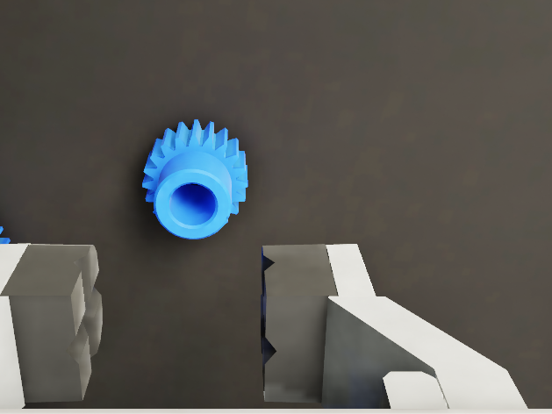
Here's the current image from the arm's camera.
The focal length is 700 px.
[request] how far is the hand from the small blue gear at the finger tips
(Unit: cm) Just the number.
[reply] 3.0
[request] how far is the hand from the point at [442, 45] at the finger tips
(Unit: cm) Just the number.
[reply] 7.6
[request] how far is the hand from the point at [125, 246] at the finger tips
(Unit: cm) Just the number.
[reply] 5.5
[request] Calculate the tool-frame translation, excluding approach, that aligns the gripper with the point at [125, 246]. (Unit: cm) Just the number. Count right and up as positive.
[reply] [-1.7, -2.0]
